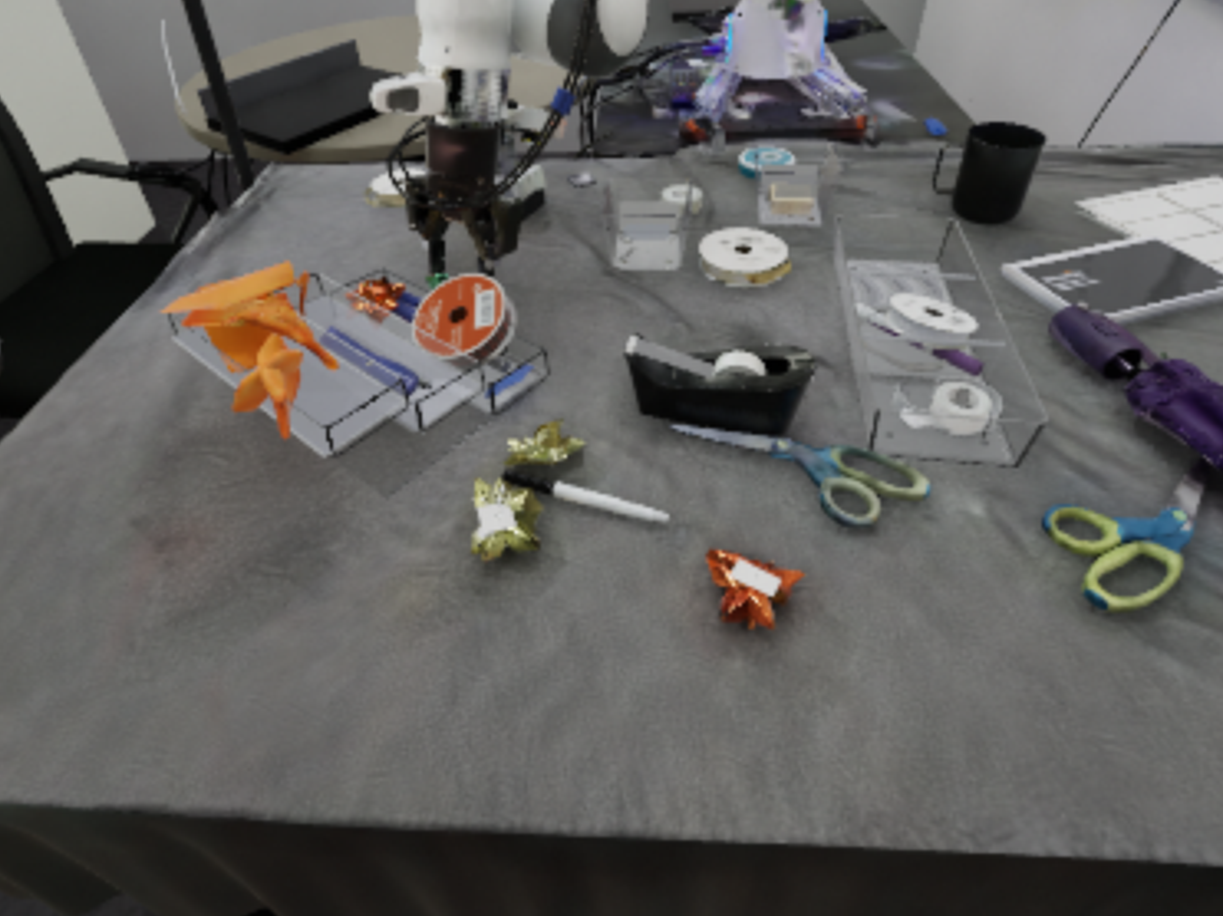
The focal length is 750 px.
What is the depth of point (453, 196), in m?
0.771
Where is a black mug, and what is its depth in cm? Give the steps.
Pixel: (1000, 156)
Edges: (965, 220), (1002, 122)
Size in the image = sqrt((1002 - 965)^2 + (220 - 122)^2) = 105 px
Physical size ≈ 12.7 cm
Depth = focal length * physical size / size in the image = 750 * 12.7 / 105 = 90.7 cm
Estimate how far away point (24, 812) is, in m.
0.445
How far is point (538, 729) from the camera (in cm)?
45.8
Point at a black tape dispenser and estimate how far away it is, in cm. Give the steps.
Pixel: (749, 413)
Edges: (630, 379), (807, 393)
Size in the image = sqrt((807 - 630)^2 + (393 - 379)^2) = 178 px
Physical size ≈ 14.8 cm
Depth = focal length * physical size / size in the image = 750 * 14.8 / 178 = 62.4 cm
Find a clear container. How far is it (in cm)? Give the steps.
Pixel: (637, 232)
Edges: (604, 224), (688, 224)
Size in the image = 688 - 604 = 84 px
Physical size ≈ 9.3 cm
Depth = focal length * physical size / size in the image = 750 * 9.3 / 84 = 83.0 cm
